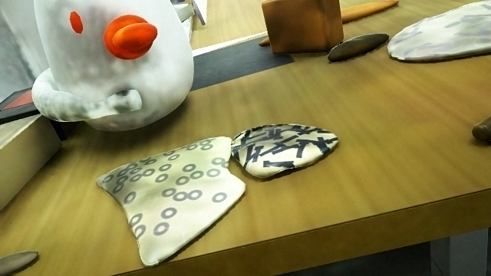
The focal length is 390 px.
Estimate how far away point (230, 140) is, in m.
0.340
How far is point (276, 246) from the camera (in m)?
0.229
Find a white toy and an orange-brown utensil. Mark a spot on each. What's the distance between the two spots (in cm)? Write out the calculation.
White toy: pixel (85, 80), depth ≈ 34.4 cm
Orange-brown utensil: pixel (354, 15), depth ≈ 56.1 cm
Gap across the image ≈ 32.5 cm
Depth gap = 56.1 - 34.4 = 21.7 cm
Straight-line distance = √(gap across the image² + depth gap²) = √(32.5² + 21.7²) = 39.1 cm
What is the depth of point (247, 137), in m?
0.333
